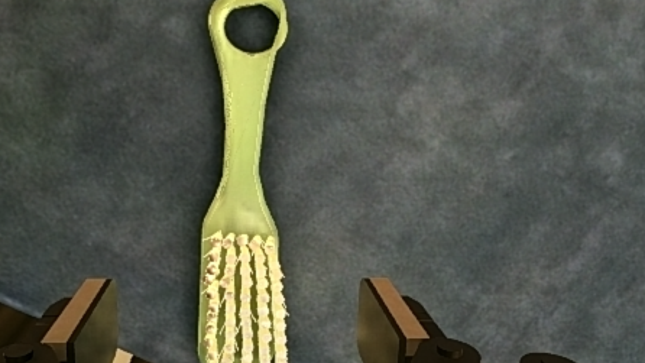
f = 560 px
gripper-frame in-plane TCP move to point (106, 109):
0.051 m left / 0.049 m up
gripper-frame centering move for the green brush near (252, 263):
0.005 m right / 0.014 m down
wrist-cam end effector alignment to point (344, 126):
0.043 m right / 0.041 m up
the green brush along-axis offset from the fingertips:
0.074 m
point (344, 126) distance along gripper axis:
0.081 m
